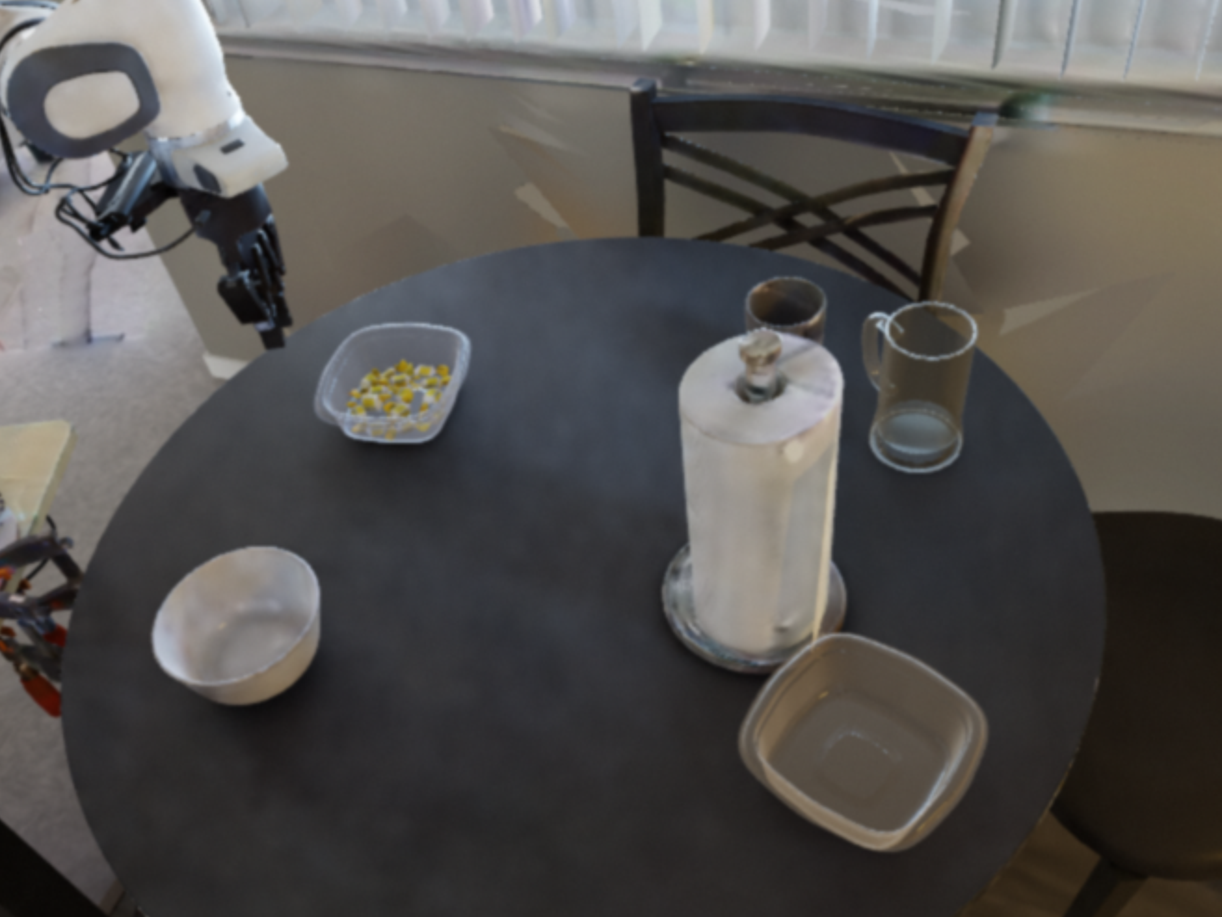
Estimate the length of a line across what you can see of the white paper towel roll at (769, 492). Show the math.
Actual size: about 11.9 cm
Edges: (686, 492), (835, 492)
Size in the image = 835 - 686 = 149 px
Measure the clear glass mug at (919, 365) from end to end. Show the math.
Actual size: about 17.4 cm
Edges: (919, 303), (919, 472)
Size in the image = 472 - 303 = 169 px
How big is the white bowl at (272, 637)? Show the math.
Actual size: about 16.0 cm
Edges: (154, 625), (319, 625)
Size in the image = 319 - 154 = 165 px
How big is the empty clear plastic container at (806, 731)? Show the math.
Actual size: about 17.8 cm
Edges: (770, 677), (957, 802)
Size in the image = sqrt((957 - 770)^2 + (802 - 677)^2) = 225 px
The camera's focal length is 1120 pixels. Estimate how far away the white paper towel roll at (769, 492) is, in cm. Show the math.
Distance from the camera = focal length * actual size / size in the image = 1120 * 11.9 / 149 = 89.4 cm
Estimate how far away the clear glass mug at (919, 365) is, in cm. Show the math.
Distance from the camera = focal length * actual size / size in the image = 1120 * 17.4 / 169 = 115.3 cm
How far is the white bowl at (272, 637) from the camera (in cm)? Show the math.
Distance from the camera = focal length * actual size / size in the image = 1120 * 16.0 / 165 = 108.6 cm
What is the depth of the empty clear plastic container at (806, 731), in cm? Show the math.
Distance from the camera = focal length * actual size / size in the image = 1120 * 17.8 / 225 = 88.6 cm
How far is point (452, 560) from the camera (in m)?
1.171
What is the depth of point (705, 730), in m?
0.999
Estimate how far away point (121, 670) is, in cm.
113.0
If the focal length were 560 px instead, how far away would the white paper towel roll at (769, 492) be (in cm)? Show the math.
Distance from the camera = focal length * actual size / size in the image = 560 * 11.9 / 149 = 44.7 cm
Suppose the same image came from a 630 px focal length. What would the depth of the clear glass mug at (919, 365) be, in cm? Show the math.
Distance from the camera = focal length * actual size / size in the image = 630 * 17.4 / 169 = 64.9 cm
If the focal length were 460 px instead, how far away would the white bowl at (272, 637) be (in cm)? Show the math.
Distance from the camera = focal length * actual size / size in the image = 460 * 16.0 / 165 = 44.6 cm
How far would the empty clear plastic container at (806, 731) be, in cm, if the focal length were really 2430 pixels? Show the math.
Distance from the camera = focal length * actual size / size in the image = 2430 * 17.8 / 225 = 192.2 cm
